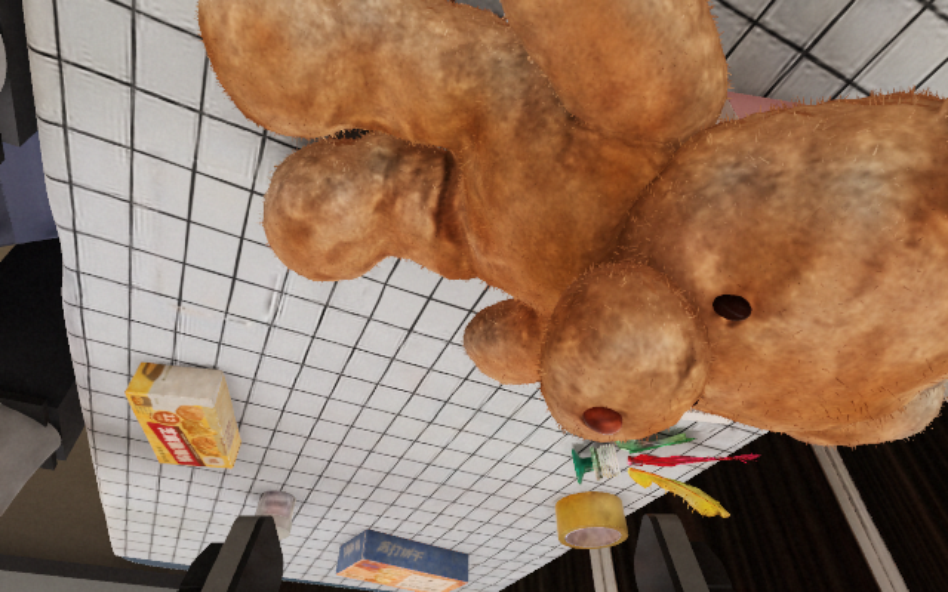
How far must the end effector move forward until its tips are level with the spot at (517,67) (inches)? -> 6.5
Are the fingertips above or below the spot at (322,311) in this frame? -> below
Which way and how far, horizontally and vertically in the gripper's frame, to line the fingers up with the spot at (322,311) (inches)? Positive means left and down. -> 5.1, 4.7
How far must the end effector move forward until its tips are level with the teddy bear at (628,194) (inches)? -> 4.5
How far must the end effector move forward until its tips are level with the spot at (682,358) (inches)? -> 2.2
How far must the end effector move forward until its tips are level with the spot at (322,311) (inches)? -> 12.5
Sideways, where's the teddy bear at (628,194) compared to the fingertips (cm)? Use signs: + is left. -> -6.5
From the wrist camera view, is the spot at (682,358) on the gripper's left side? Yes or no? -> no
